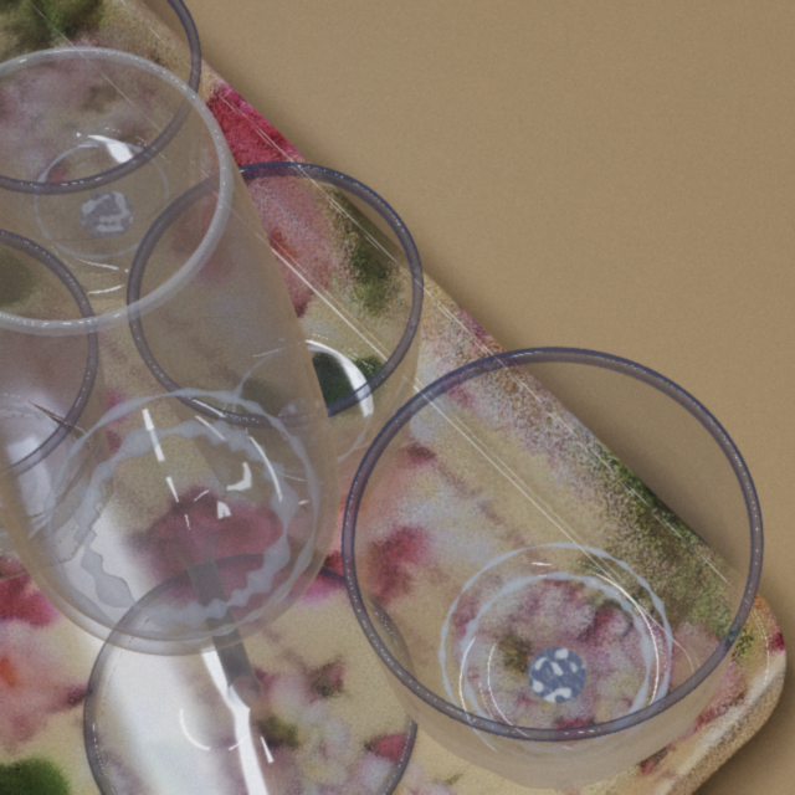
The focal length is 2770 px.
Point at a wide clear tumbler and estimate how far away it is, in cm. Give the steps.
Position in the image: (570, 481)
Edges: (458, 757), (633, 361)
Apparent span = sqrt((633 - 458)^2 + (757 - 361)^2) = 433 px
True span ≈ 8.8 cm
Distance from the camera = focal length * true span / apparent span = 2770 * 8.8 / 433 = 56.3 cm
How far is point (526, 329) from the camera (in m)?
0.68
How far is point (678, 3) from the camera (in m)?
0.72
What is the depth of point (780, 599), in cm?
64.8
